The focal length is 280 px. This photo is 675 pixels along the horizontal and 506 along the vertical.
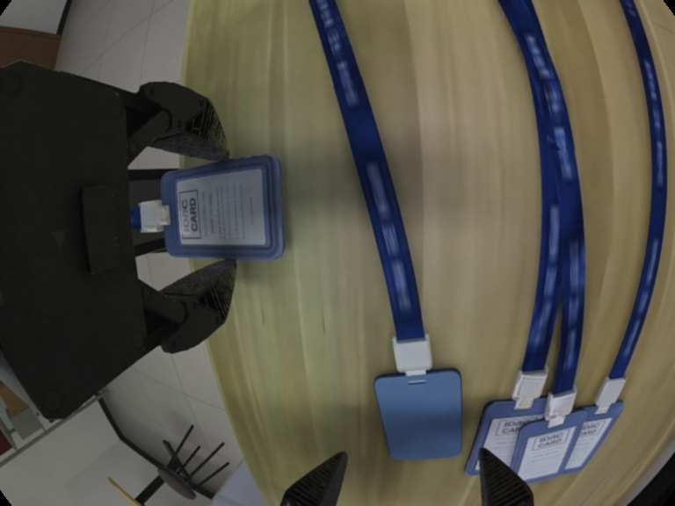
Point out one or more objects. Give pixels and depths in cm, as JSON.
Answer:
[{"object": "blue lanyard", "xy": [635, 328], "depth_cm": 13.3}, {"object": "blue badge holder", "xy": [236, 206], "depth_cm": 17.9}]

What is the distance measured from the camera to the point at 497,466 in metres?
0.12

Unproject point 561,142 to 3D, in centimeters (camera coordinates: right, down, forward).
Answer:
(14.2, -7.0, 13.2)

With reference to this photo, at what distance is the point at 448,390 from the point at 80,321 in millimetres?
222

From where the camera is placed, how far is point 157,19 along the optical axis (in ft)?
3.24

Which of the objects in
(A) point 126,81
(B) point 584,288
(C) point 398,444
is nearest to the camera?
(B) point 584,288

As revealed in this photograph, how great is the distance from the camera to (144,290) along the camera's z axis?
0.287 feet

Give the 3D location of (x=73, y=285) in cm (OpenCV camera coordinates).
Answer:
(-6.1, 0.8, 4.6)

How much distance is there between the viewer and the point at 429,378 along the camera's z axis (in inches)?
7.49

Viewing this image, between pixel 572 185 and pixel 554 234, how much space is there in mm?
35

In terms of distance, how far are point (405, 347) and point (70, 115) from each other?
8.31 inches

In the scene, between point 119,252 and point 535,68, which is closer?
point 119,252

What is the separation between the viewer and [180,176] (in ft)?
0.61

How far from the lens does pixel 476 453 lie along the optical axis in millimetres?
196

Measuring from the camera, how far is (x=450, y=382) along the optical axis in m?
0.19

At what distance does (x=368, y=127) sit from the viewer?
0.17 meters

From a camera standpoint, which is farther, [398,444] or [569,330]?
[398,444]
